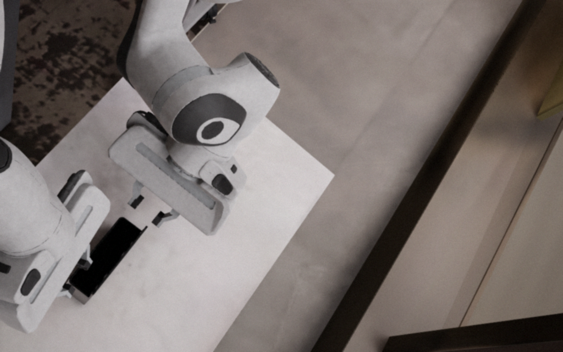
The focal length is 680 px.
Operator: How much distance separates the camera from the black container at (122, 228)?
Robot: ~1.04 m
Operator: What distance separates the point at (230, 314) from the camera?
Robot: ~1.10 m
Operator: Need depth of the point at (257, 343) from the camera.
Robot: ~1.89 m
